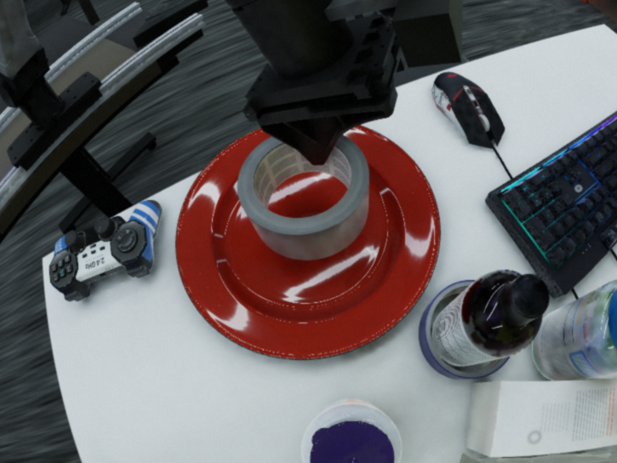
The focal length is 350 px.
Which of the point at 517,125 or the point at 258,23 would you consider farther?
the point at 517,125

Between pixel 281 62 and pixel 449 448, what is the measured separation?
32.2 cm

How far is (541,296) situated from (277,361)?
0.719 feet

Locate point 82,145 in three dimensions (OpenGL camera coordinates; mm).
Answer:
(-405, 146, -513)

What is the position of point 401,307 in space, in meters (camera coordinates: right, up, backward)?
(0.078, -0.065, -0.280)

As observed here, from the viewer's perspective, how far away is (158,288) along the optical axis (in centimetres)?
33.3

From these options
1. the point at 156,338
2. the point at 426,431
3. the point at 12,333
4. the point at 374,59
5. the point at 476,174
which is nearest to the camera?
the point at 374,59

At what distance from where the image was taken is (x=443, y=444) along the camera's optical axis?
9.53 inches

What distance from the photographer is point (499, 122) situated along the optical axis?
364mm

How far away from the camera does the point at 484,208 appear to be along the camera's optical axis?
1.092 feet

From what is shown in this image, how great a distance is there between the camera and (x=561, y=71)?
1.372 feet

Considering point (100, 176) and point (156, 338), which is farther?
point (100, 176)

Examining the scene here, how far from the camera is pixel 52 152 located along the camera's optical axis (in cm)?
45.5

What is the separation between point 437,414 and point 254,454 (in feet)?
0.526

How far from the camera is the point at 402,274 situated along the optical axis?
0.978ft

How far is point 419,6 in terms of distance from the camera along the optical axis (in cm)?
12.0

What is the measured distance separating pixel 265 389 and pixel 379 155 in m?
0.258
